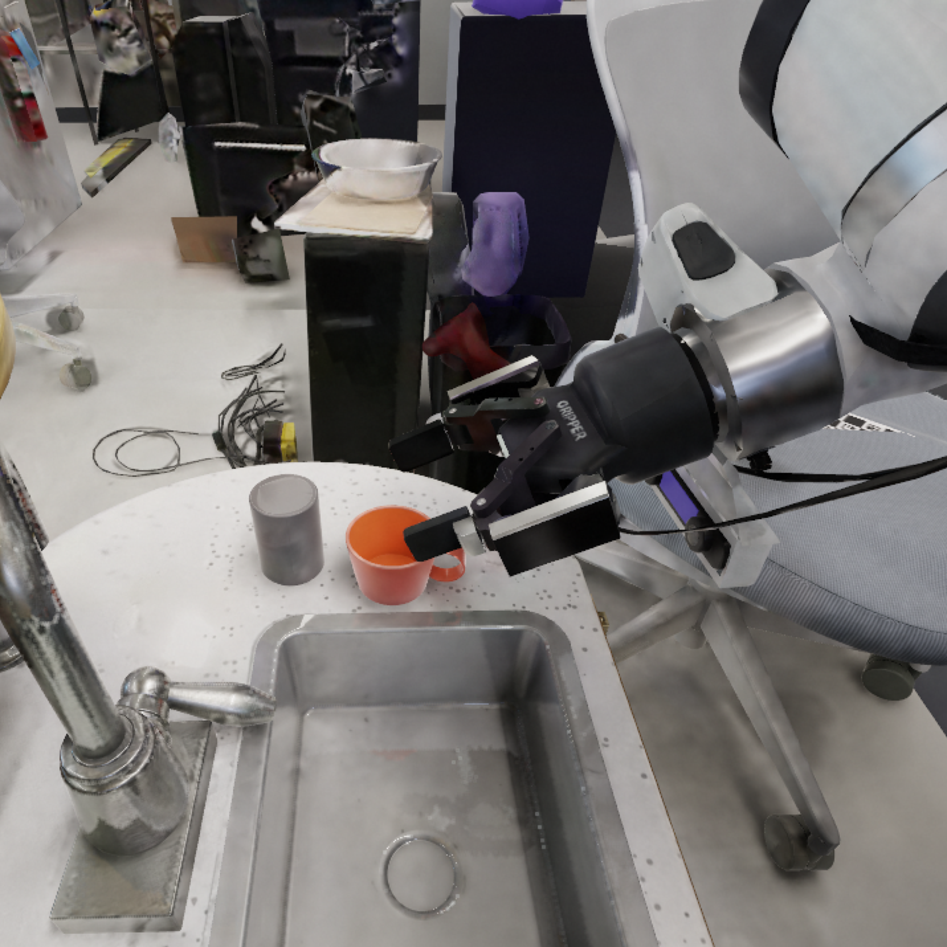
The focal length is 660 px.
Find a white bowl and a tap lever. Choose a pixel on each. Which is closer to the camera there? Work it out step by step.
White bowl: at (412, 162), depth ≈ 120.6 cm
Tap lever: at (220, 702), depth ≈ 32.5 cm
Depths: 32.5 < 120.6
Answer: tap lever
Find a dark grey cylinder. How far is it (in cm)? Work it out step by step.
Location: (298, 558)
Edge pixels: (281, 474), (291, 585)
Size in the image = √((291 − 281)² + (585 − 474)²) = 111 px
True size ≈ 7.2 cm
Distance from the camera = focal length × true size / size in the image = 660 × 7.2 / 111 = 42.8 cm
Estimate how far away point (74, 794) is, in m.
0.26
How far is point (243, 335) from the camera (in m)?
1.98
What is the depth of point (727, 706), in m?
1.00
